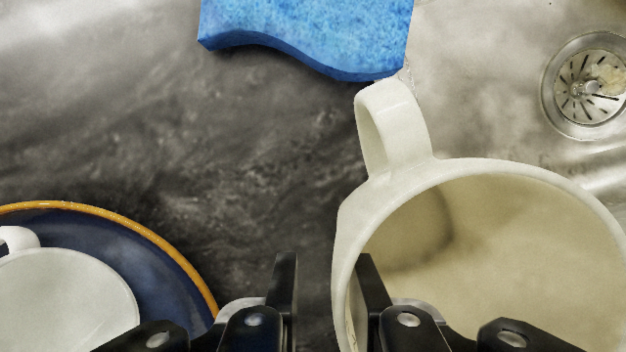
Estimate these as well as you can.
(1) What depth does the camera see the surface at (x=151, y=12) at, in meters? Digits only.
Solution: 0.189
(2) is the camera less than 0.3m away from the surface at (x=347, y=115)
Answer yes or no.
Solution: yes
